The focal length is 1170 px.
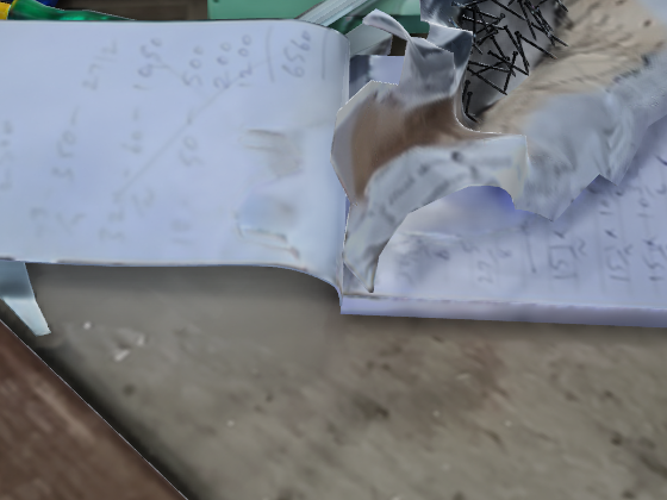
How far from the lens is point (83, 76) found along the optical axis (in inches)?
15.60

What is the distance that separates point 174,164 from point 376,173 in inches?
2.87

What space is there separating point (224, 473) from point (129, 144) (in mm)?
113

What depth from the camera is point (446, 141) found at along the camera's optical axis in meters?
0.348

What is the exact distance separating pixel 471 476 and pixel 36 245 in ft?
0.486

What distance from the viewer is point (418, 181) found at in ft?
1.130

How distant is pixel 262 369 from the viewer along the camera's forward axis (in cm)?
35.7

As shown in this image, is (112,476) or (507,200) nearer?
(112,476)

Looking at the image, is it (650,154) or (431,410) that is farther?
(650,154)

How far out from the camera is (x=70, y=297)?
369mm

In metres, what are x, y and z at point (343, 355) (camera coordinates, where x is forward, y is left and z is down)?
(0.361, -0.003, 0.032)

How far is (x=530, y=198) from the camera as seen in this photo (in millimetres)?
360

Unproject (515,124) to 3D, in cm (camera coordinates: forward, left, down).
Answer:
(38.2, -5.9, -4.1)

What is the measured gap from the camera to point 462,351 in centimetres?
36.4

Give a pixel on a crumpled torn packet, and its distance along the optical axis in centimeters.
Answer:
(542, 17), 41.1 centimeters

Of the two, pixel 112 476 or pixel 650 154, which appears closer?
pixel 112 476

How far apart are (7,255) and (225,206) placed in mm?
69

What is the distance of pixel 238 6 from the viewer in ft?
1.436
